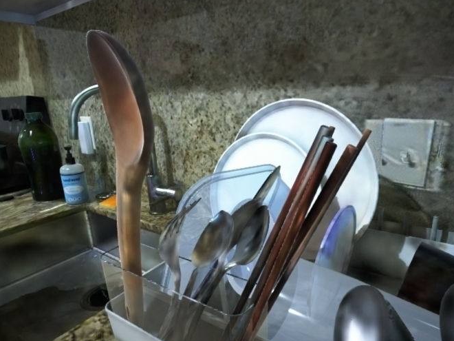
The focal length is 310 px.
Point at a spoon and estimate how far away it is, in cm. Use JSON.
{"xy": [248, 246], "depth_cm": 27.0}
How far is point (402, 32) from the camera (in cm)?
48.3
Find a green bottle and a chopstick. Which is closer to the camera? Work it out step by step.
Green bottle: at (45, 177), depth ≈ 99.3 cm
Chopstick: at (255, 298), depth ≈ 24.1 cm
Depths: 24.1 < 99.3
Answer: chopstick
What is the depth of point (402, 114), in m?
0.511
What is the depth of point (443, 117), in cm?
47.9
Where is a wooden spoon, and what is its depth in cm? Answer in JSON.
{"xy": [135, 143], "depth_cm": 24.0}
